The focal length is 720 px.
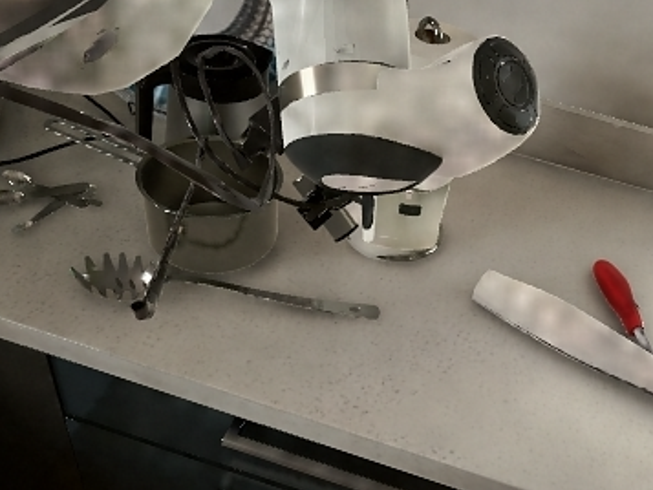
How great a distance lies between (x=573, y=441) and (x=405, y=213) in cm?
35.4

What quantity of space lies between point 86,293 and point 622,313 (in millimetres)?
660

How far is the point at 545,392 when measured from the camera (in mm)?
805

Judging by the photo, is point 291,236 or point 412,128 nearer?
point 412,128

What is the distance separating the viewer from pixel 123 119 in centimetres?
116.5

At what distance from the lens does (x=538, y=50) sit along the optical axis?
1095 mm

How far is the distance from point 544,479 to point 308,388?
269 millimetres

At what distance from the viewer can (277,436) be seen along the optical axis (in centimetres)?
84.3

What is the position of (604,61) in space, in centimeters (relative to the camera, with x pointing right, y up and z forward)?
(42.9, 28.4, 106.7)

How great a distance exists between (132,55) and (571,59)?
0.928m

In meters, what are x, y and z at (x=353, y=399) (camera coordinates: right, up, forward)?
(0.032, -0.169, 0.783)

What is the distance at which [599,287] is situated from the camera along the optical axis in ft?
3.115

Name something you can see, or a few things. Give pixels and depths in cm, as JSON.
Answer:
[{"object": "steel pasta server", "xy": [96, 276], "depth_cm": 87.9}, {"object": "red-handled utensil", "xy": [617, 280], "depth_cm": 92.3}]

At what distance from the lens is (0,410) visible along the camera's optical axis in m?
1.012

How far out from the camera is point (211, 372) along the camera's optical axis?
80.0cm

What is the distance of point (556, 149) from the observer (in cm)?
115.7
